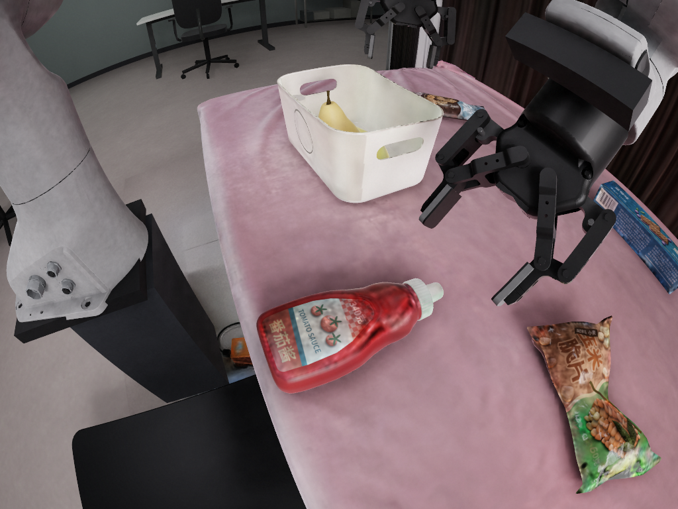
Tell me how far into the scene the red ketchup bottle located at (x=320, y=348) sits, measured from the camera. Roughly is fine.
The distance between the lens and the red ketchup bottle located at (x=320, y=348) is 25cm.
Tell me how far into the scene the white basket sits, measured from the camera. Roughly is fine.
The distance between the lens and the white basket is 36cm.
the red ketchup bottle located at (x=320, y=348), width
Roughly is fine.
The real width of the red ketchup bottle located at (x=320, y=348) is roughly 7cm.
